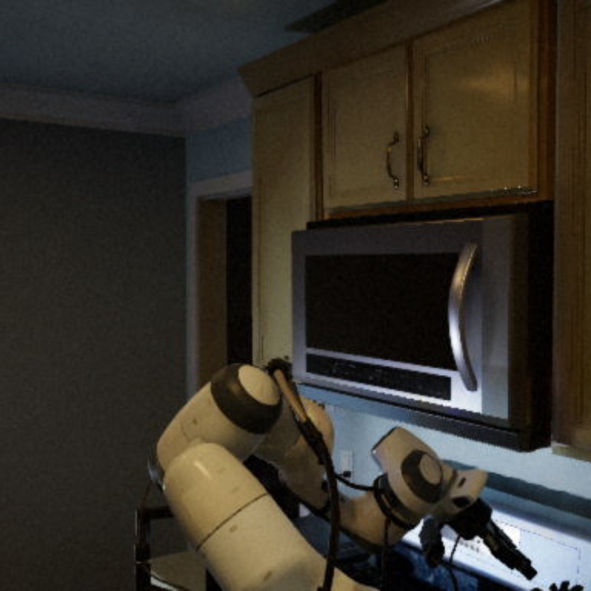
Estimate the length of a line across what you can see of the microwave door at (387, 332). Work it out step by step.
Physical size ≈ 37.5 cm
Opposite edges: (387, 223), (387, 399)
Size in the image = 399 - 223 = 176 px
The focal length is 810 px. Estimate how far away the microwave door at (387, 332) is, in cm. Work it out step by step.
Distance from the camera = focal length * physical size / size in the image = 810 * 37.5 / 176 = 172.6 cm
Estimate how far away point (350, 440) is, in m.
2.57
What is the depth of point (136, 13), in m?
2.26
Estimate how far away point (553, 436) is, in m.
1.49
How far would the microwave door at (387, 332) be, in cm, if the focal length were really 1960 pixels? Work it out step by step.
Distance from the camera = focal length * physical size / size in the image = 1960 * 37.5 / 176 = 417.6 cm
